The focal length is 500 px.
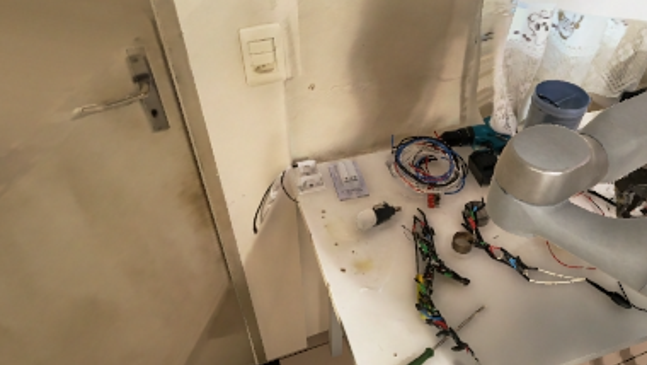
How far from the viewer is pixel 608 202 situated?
111.8 cm

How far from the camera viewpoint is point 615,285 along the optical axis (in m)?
0.956

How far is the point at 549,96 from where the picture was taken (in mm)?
1244

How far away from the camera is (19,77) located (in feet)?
2.919

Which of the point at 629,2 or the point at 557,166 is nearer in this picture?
the point at 557,166

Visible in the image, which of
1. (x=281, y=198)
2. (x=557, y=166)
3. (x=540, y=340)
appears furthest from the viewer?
(x=281, y=198)

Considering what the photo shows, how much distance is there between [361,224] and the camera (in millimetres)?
1059

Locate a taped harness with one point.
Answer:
(426, 258)

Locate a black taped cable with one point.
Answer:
(482,246)

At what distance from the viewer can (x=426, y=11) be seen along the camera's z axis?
1.049 m

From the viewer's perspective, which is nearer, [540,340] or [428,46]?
[540,340]

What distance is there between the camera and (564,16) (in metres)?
1.149

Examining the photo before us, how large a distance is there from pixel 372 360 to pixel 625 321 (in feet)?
1.631

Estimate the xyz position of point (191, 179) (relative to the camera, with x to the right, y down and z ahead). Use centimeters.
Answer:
(-28.8, -0.5, 114.8)

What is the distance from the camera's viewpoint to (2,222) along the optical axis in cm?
106.7

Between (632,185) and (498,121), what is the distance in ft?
1.245

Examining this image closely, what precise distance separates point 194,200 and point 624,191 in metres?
0.910

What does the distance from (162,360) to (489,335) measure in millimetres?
1089

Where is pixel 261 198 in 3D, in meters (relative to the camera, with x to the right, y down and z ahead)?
(-0.146, 0.041, 1.251)
